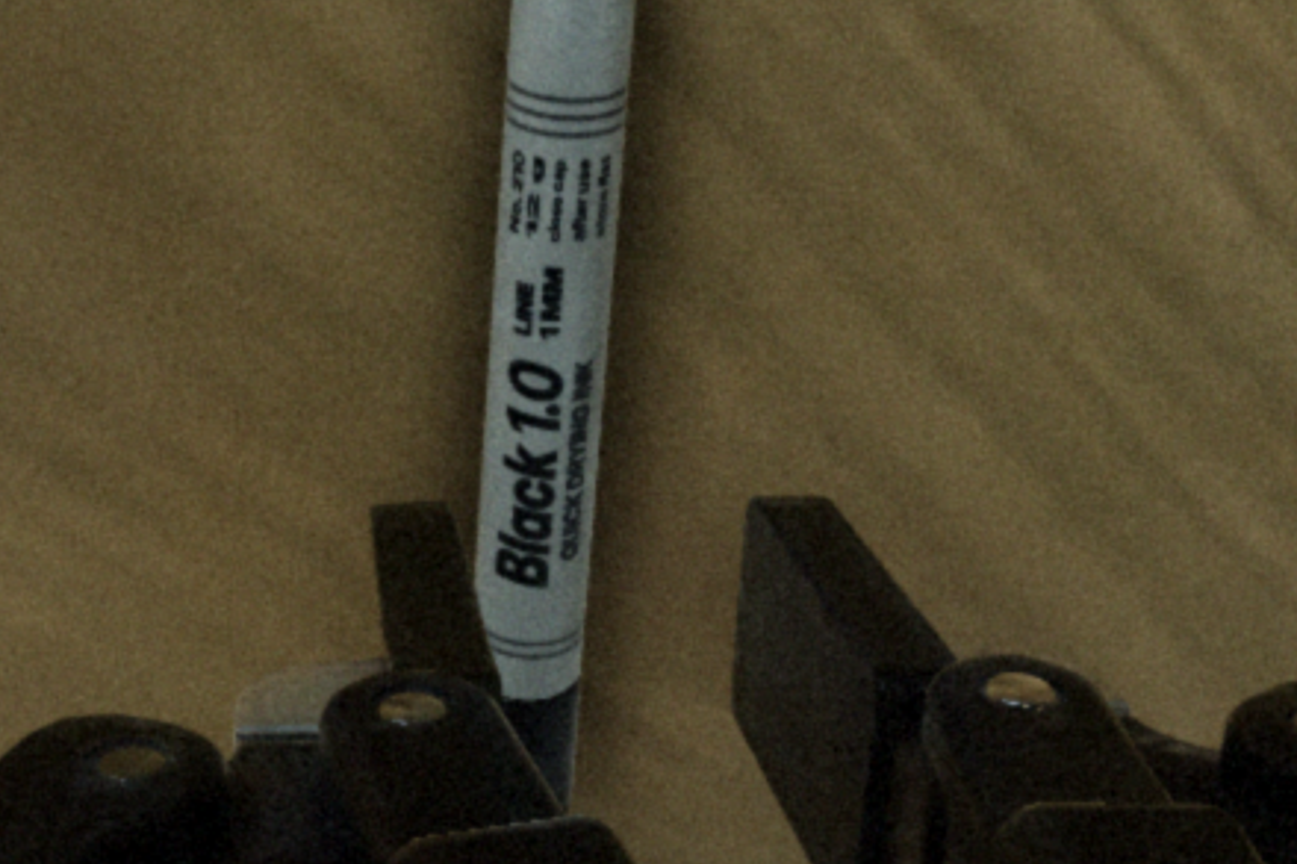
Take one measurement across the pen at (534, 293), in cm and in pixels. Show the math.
True size ≈ 1.1 cm
Endpoints: (492, 291), (609, 299)
Size in pixels = √((609 − 492)² + (299 − 291)²) = 117 px
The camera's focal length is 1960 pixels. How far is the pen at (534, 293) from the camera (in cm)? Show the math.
Distance from the camera = focal length × true size / size in pixels = 1960 × 1.1 / 117 = 18.4 cm
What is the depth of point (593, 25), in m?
0.17
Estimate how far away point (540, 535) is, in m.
0.20
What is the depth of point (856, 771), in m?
0.14
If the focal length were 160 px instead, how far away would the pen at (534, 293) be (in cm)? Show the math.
Distance from the camera = focal length × true size / size in pixels = 160 × 1.1 / 117 = 1.5 cm
